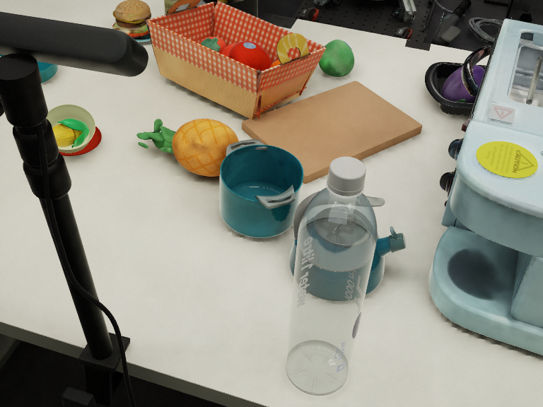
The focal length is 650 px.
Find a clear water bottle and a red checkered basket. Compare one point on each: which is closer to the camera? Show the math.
Clear water bottle: at (343, 237), depth ≈ 56.2 cm
Red checkered basket: at (286, 78), depth ≈ 108.7 cm
Depths: 56.2 < 108.7
Answer: clear water bottle
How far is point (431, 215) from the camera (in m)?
0.955
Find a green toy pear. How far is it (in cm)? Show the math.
Position in the image: (332, 63)
Opposite edges: (332, 76), (344, 41)
Apparent size = √((344 - 332)² + (76 - 41)²) = 37 px
Actual size ≈ 6.7 cm
Depth = focal length · actual size / apparent size = 650 · 6.7 / 37 = 117.7 cm
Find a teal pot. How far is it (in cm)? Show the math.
Position in the image: (255, 177)
Opposite edges: (252, 237), (266, 145)
Apparent size = √((266 - 252)² + (237 - 145)²) = 93 px
Actual size ≈ 13.5 cm
Depth = focal length · actual size / apparent size = 650 · 13.5 / 93 = 94.4 cm
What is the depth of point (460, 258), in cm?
82.9
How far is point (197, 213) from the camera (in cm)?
93.4
